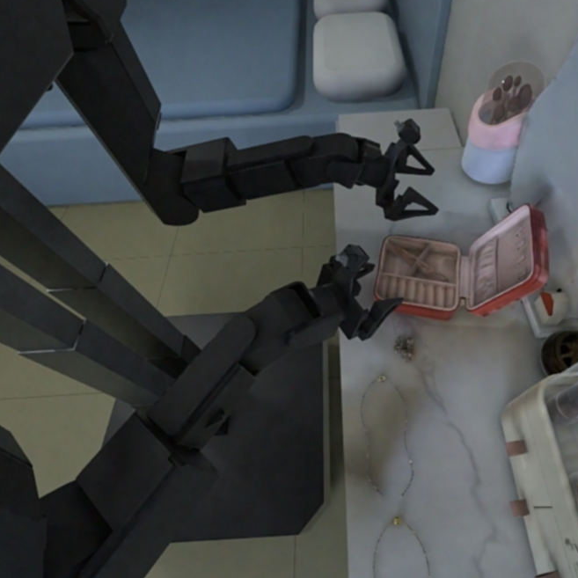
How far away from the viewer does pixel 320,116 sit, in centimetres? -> 148.1 cm
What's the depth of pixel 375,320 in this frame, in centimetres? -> 50.7 cm
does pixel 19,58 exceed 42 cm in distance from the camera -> No
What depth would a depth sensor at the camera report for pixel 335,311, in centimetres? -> 48.6 cm
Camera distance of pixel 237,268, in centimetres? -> 168.1 cm
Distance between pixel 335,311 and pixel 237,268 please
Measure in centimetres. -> 123.2 cm
